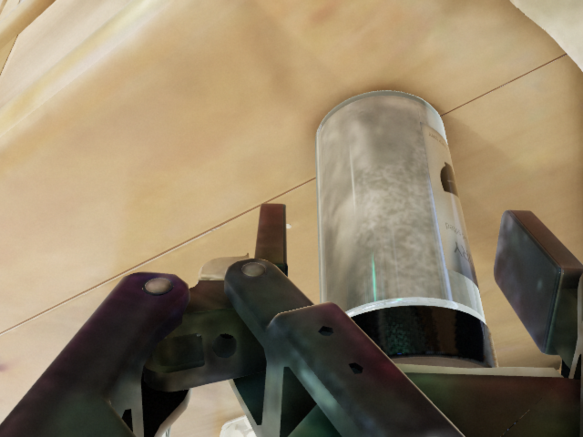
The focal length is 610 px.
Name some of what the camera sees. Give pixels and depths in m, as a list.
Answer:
- spice jar [400, 171]: 0.166 m

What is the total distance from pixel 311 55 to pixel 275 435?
11.4 cm

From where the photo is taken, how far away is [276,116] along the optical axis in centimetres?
19.8

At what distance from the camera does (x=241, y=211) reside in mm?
238

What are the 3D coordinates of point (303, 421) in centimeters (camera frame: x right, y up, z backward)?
(0.2, -3.1, -9.1)

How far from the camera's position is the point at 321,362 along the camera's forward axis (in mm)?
86

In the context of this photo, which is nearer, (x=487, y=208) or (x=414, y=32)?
(x=414, y=32)

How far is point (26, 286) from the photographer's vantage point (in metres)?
0.28

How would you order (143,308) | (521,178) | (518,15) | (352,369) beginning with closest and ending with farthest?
(352,369)
(143,308)
(518,15)
(521,178)

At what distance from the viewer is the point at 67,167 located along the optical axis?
0.22 m

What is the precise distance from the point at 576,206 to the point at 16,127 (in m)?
0.21

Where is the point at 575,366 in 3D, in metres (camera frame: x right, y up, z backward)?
(0.049, -0.025, -0.104)

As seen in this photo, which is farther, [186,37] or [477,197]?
[477,197]

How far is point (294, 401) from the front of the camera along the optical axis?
100mm

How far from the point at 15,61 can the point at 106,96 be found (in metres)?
0.28

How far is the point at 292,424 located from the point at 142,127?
0.13 metres

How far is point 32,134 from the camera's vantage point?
0.675 ft

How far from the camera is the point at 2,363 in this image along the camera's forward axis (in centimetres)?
35.4
